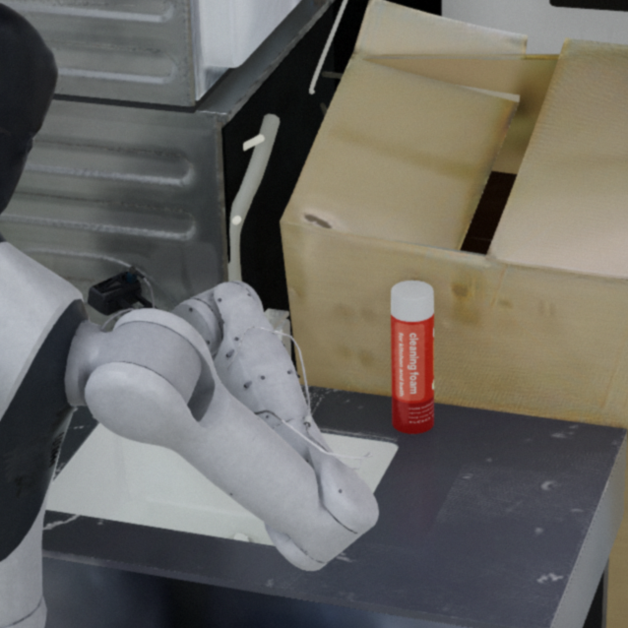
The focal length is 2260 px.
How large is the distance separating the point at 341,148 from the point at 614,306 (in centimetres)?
51.9

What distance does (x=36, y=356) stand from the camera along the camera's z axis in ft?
8.22

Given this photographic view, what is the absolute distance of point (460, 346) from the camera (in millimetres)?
3198

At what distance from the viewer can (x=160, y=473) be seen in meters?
3.32

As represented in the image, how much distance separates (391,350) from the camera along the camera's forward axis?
3.16m

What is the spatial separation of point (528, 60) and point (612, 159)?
1.038 feet

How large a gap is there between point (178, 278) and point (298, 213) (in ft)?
1.51

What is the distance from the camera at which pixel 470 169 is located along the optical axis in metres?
3.38

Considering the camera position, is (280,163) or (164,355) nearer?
(164,355)

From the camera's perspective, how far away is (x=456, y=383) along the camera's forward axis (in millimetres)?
3240

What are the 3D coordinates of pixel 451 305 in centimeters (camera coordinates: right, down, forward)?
(19.2, -1.2, 315.9)

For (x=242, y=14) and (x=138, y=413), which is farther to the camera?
(x=242, y=14)

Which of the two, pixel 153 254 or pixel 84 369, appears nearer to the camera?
pixel 84 369

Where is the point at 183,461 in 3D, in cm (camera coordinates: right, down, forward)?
(-19.0, 21.5, 329.9)

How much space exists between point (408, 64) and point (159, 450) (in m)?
0.73

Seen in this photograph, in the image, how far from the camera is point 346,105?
11.267 feet

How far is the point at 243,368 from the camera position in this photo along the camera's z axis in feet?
9.05

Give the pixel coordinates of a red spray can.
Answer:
(411, 345)
